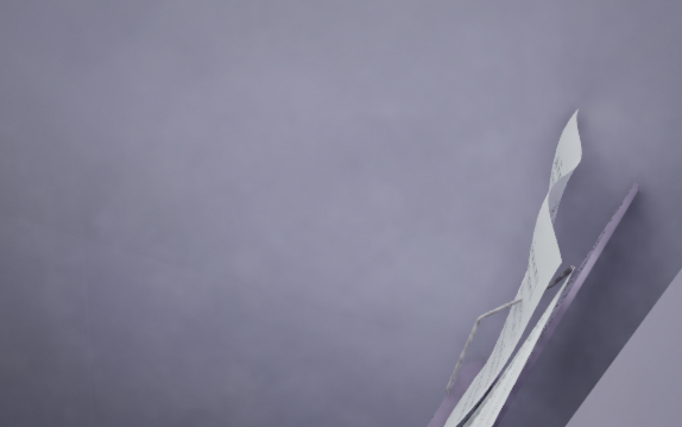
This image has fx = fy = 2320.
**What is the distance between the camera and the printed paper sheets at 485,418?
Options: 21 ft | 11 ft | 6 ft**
6 ft

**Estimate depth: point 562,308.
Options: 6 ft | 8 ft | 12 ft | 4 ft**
6 ft

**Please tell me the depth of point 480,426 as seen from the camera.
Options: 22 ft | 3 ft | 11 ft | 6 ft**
6 ft

